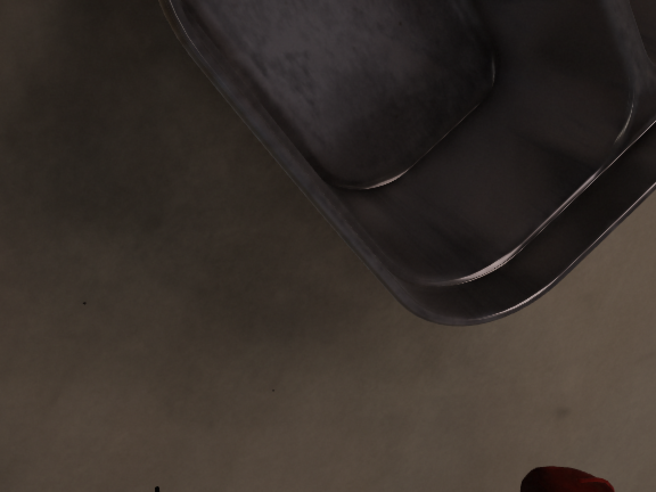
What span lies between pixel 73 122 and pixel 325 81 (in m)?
0.07

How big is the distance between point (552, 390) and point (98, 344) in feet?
0.67

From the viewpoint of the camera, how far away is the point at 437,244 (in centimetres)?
21.9

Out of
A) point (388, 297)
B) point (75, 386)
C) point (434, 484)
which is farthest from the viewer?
point (434, 484)

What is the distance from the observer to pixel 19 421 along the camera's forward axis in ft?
0.73

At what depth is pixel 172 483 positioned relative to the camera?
260mm

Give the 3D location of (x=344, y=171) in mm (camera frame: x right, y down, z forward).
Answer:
(5, -22, 235)

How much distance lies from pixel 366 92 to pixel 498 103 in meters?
0.04

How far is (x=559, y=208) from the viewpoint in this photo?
21.4cm

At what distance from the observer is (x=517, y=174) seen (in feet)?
0.74

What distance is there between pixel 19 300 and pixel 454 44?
141 mm

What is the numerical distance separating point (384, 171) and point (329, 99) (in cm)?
3.2

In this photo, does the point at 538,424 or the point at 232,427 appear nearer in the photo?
the point at 232,427

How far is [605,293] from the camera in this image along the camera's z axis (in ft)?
1.08

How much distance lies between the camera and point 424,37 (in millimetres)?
228

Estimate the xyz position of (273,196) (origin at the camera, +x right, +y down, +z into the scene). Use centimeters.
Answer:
(-1.6, -1.4, 23.0)

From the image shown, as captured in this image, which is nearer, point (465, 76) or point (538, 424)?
point (465, 76)

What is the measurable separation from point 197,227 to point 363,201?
49mm

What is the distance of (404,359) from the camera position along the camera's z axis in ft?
0.95

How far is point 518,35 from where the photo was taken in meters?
0.23

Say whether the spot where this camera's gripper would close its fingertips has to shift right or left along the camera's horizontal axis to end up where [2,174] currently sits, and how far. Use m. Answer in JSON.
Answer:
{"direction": "left", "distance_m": 0.080}

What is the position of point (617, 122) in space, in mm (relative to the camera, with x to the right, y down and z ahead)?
(78, -33, 213)

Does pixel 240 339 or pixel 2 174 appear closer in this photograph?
pixel 2 174

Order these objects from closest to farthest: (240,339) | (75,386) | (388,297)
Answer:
1. (75,386)
2. (240,339)
3. (388,297)

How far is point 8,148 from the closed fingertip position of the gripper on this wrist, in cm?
12.4

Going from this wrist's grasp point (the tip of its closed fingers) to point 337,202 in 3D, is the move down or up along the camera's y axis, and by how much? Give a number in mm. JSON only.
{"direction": "up", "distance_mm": 53}

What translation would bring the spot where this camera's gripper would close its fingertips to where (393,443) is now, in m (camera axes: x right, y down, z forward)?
(0.023, 0.033, 0.190)
